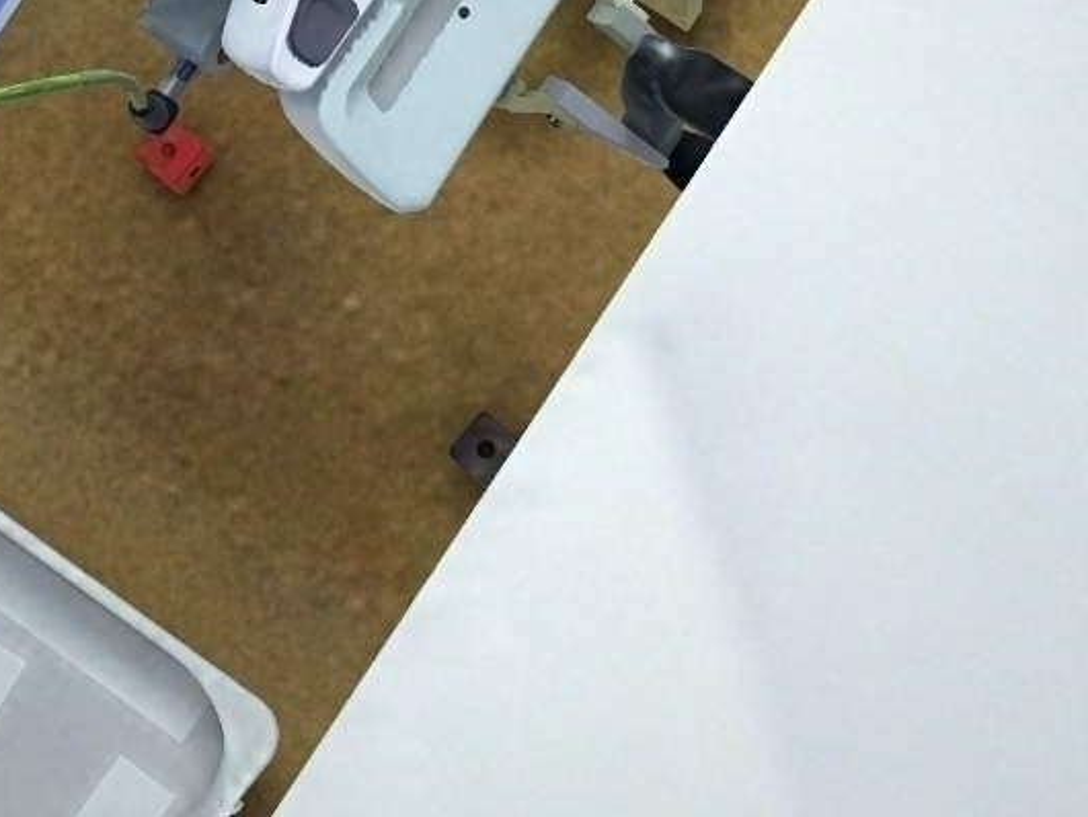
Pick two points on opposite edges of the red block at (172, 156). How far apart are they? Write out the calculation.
Physical span ≈ 3.5 cm
Edges: (156, 176), (192, 133)
Span in the image = √((192 - 156)² + (176 - 133)²) = 56 px
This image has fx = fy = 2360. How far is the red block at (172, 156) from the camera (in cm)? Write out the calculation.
Depth = focal length × physical span / span in the image = 2360 × 3.5 / 56 = 147.5 cm
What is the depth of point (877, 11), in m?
0.813
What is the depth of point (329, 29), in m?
0.929
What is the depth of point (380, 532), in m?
1.460
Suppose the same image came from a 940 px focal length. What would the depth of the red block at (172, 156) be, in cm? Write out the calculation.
Depth = focal length × physical span / span in the image = 940 × 3.5 / 56 = 58.8 cm
